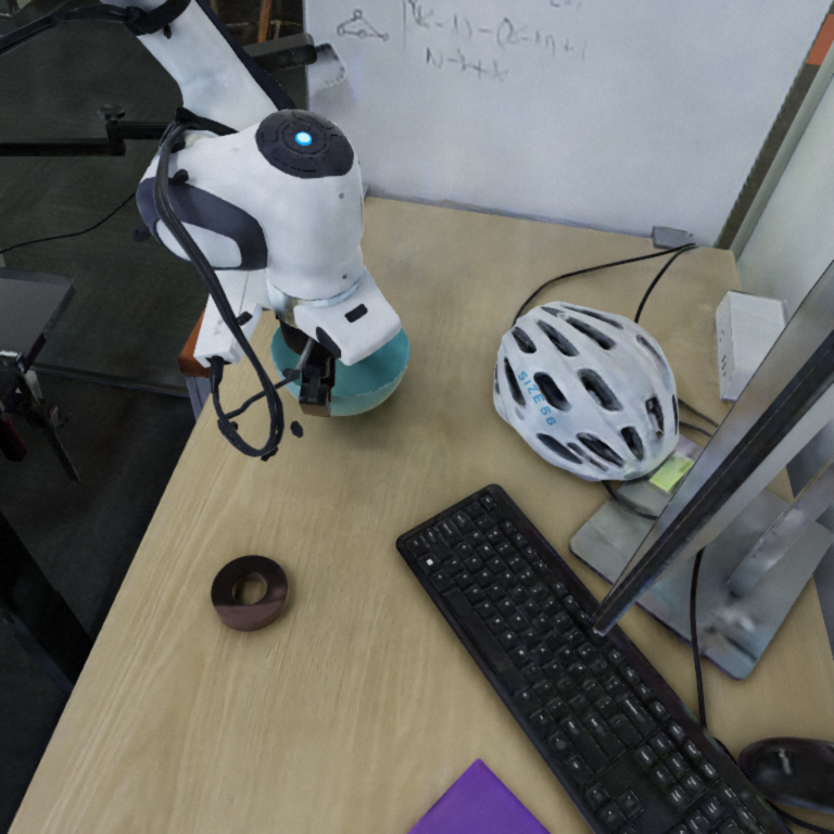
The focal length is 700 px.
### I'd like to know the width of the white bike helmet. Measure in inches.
Maybe 8.6 inches.

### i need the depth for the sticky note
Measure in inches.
It's about 33.9 inches away.

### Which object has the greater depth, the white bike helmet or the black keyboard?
Looks like the white bike helmet.

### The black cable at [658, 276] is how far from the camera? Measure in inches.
Roughly 35.7 inches from the viewpoint.

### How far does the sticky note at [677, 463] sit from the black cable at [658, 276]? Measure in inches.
Roughly 9.5 inches in a straight line.

